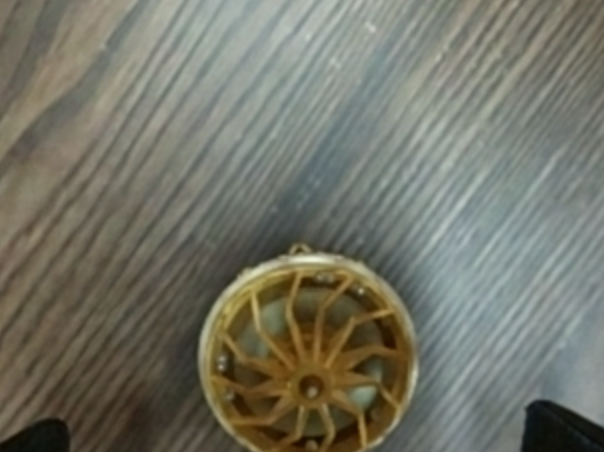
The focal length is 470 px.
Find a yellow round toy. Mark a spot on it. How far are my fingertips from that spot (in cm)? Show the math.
Where the fingertips would meet: at (300, 437), depth ≈ 9.4 cm
Yellow round toy: at (319, 341), depth ≈ 9.9 cm
Ahead = object depth - fingertip depth = 9.9 - 9.4 = 0.5 cm
Right of the fingertips ≈ 0.4 cm
Down from the fingertips ≈ -1.8 cm
Total distance = √(ahead² + right² + down²) = √(0.5² + 0.4² + (-1.8)²) = 1.9 cm
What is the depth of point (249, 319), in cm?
10.7
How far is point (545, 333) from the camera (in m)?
0.132
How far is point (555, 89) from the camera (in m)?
0.125
